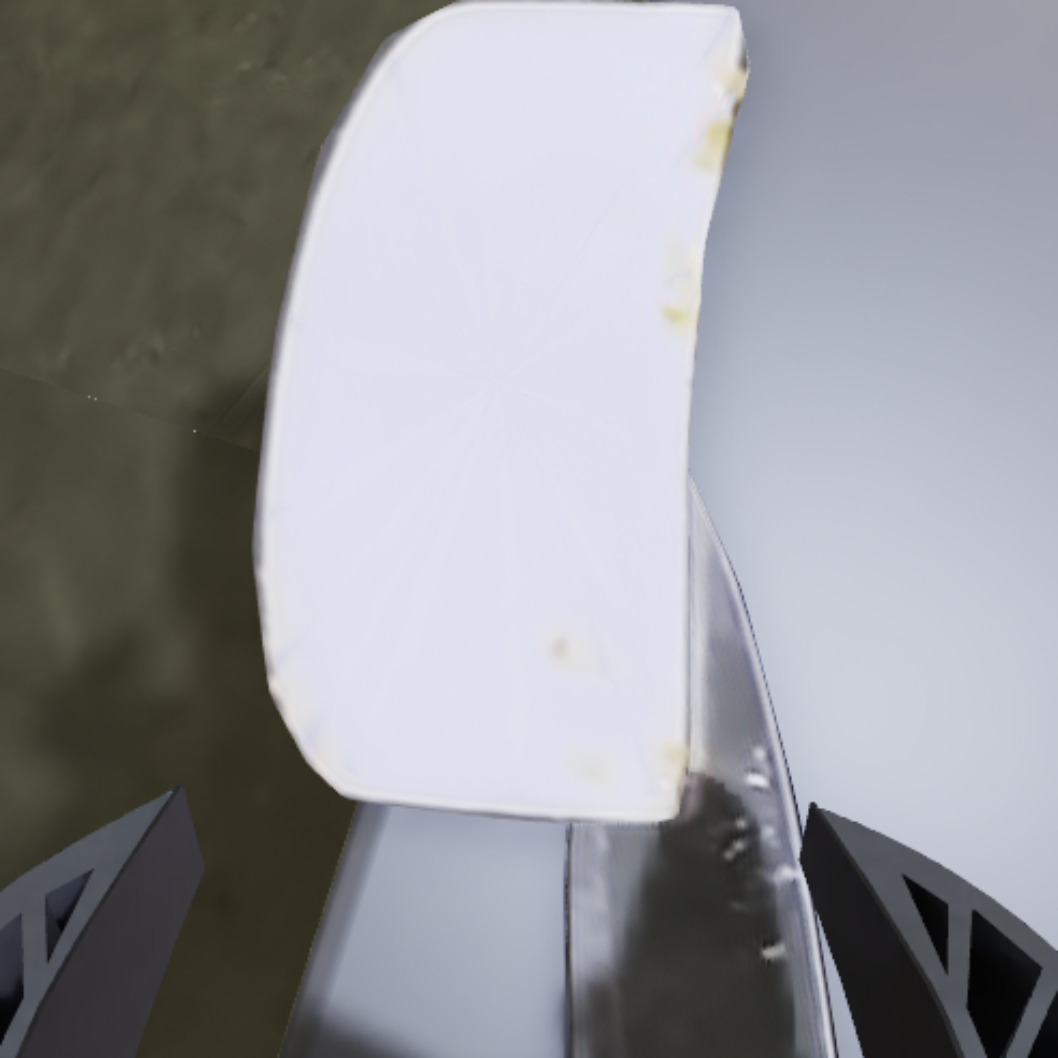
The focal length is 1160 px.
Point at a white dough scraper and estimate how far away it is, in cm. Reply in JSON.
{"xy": [478, 315], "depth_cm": 19.0}
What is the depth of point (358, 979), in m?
0.178
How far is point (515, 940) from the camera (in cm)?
18.0
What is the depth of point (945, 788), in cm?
18.6
